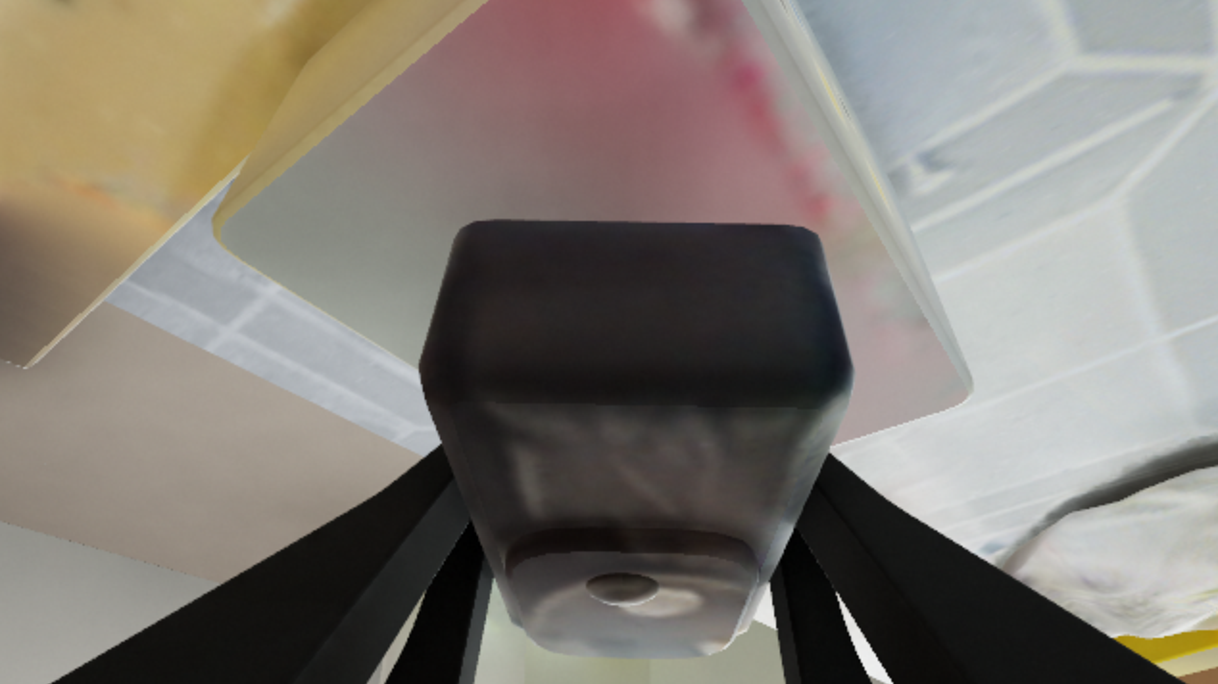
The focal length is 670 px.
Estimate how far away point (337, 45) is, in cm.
13.6
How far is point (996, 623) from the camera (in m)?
0.055
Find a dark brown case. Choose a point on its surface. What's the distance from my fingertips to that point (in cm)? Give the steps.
Where the fingertips would meet: pixel (633, 440), depth ≈ 11.4 cm
Dark brown case: pixel (704, 404), depth ≈ 6.8 cm
Forward = object depth - fingertip depth = 6.8 - 11.4 = -4.6 cm
Right of the fingertips ≈ 0.7 cm
Down from the fingertips ≈ -1.1 cm
Straight-line distance = √(forward² + right² + down²) = √((-4.6)² + 0.7² + (-1.1)²) = 4.8 cm
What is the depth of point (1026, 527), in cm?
39.5
